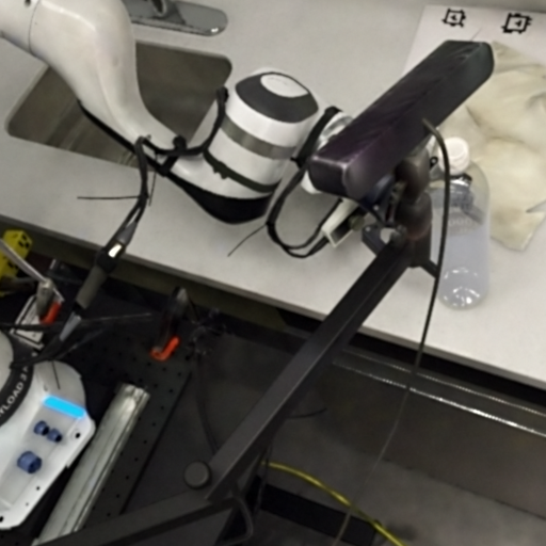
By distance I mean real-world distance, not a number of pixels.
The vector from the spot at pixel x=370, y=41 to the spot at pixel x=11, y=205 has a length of 67 cm.
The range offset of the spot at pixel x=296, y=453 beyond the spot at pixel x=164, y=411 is 84 cm.
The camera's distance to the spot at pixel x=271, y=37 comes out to 131 cm.
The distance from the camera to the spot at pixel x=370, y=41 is 125 cm.
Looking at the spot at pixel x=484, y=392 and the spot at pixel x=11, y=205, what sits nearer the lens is the spot at pixel x=484, y=392.
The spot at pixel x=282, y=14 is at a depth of 134 cm.
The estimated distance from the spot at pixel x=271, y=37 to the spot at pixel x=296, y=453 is 101 cm.
